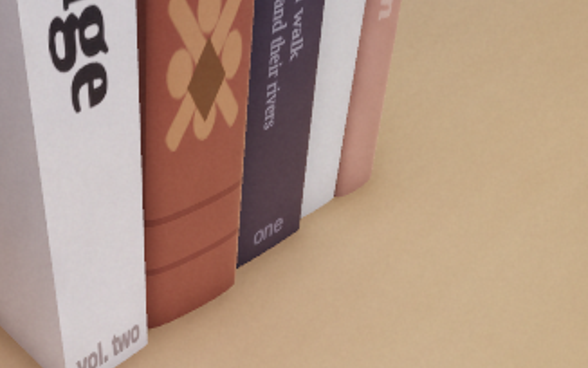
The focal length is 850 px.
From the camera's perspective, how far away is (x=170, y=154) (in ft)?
0.925

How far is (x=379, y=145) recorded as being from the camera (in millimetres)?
448

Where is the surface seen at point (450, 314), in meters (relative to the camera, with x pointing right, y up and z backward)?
(0.062, -0.053, -0.349)

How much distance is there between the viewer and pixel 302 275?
0.360 meters

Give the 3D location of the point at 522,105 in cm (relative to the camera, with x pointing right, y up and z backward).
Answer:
(12.4, 4.2, -49.3)

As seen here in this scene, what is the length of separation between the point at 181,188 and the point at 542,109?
0.873ft

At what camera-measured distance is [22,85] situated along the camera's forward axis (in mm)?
223

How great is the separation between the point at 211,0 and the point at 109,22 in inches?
1.59

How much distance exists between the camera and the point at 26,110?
228mm

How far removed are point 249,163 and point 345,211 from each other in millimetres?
82

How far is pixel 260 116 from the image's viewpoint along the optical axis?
0.322 meters

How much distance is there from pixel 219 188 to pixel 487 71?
264mm

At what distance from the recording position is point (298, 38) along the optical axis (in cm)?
31.9

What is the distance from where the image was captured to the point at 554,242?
15.52 inches

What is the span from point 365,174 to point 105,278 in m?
0.168

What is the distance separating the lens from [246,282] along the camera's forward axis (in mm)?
353

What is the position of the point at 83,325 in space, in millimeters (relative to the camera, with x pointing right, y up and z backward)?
(-72, -48, -282)

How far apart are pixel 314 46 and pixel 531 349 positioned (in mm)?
143
